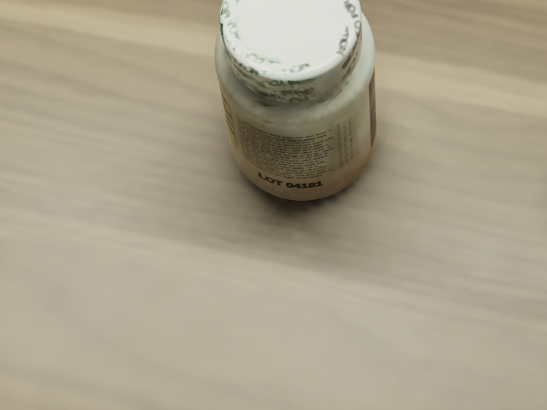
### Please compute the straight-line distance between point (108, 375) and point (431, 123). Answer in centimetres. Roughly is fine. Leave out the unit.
13

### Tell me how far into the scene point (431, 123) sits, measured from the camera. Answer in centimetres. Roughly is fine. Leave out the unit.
62

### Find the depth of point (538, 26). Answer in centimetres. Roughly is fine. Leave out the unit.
63

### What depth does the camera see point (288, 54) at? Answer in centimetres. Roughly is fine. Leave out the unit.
54

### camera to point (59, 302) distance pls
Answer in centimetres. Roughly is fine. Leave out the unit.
61

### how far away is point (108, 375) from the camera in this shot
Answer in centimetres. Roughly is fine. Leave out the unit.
60

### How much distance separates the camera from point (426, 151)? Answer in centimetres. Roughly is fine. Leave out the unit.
62

